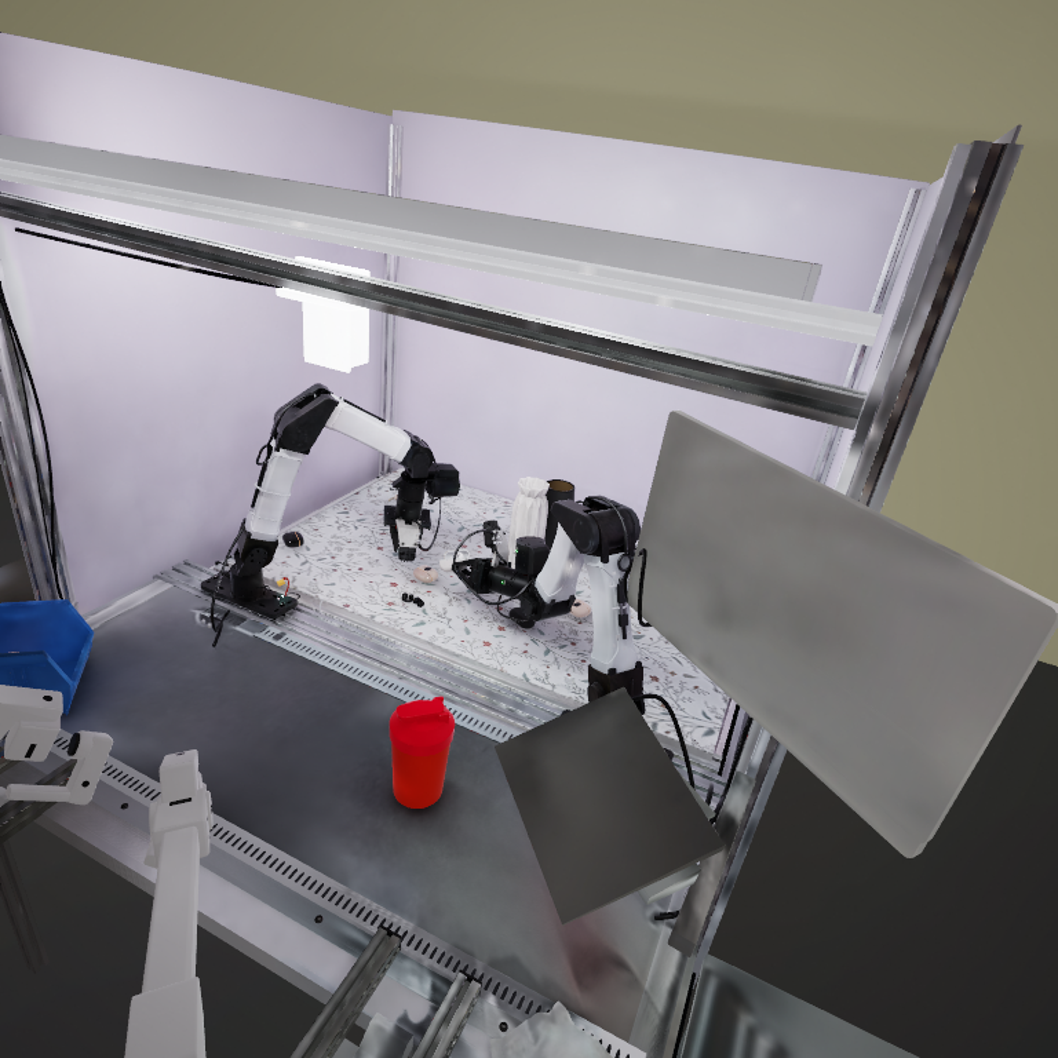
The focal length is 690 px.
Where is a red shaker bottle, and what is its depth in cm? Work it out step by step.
Position in the image: (424, 747)
Opposite edges: (391, 752), (448, 752)
Size in the image = 448 - 391 = 57 px
Physical size ≈ 8.2 cm
Depth = focal length × physical size / size in the image = 690 × 8.2 / 57 = 99.3 cm
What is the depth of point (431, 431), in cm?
205.7
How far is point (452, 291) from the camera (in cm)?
185.8
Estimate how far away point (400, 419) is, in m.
2.086
